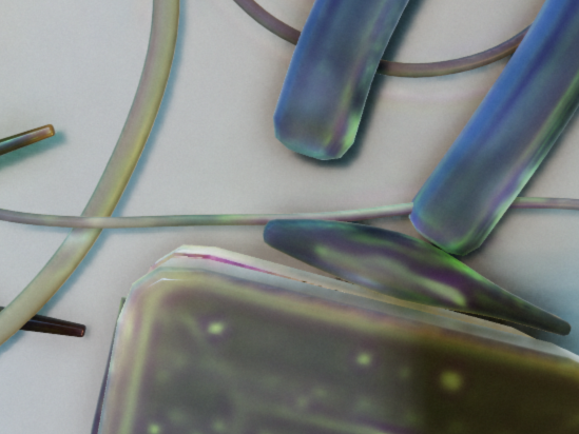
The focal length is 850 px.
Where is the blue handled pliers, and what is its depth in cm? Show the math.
Position in the image: (509, 129)
Opposite edges: (505, 67), (572, 114)
Apparent span = √((572 - 505)² + (114 - 67)²) = 82 px
Real span ≈ 1.6 cm
Depth = focal length · real span / apparent span = 850 · 1.6 / 82 = 16.6 cm
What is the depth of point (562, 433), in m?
0.150
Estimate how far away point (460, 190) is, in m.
0.164
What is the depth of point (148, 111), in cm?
16.8
